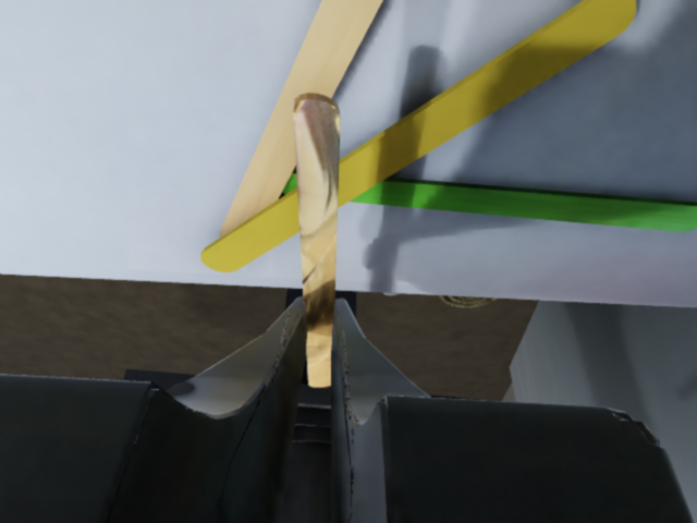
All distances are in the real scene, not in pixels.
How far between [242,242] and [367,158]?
5.3cm

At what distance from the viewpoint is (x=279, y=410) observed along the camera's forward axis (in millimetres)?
99

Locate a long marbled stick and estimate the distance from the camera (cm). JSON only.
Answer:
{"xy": [316, 145], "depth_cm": 9.1}

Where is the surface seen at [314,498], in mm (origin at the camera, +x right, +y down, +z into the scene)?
(-19, 131, 262)

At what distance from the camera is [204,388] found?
0.249 ft

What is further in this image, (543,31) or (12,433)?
(543,31)

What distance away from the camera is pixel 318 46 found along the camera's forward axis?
105mm

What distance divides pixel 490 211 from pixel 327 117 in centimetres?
8.0

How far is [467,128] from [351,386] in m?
0.075

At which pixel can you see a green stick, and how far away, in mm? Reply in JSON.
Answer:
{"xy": [473, 201], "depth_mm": 144}

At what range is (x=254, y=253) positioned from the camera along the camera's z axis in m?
0.160

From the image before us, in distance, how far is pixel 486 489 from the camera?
3.0 centimetres

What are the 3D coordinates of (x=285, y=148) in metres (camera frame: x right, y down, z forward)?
(-0.017, -0.030, 0.128)

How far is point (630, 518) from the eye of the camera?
29 millimetres

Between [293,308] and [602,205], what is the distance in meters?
0.098

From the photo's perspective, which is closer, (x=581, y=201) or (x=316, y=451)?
(x=581, y=201)

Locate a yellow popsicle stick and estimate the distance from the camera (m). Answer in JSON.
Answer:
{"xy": [459, 111], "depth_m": 0.117}

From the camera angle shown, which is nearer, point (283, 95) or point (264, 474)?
point (264, 474)

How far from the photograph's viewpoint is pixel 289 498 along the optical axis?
0.264 m

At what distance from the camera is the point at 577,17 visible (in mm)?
99
